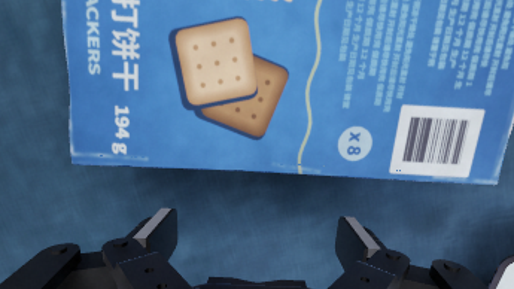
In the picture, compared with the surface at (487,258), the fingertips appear higher.
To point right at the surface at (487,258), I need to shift 166 mm to the right and 43 mm down.
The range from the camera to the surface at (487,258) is 202 mm.
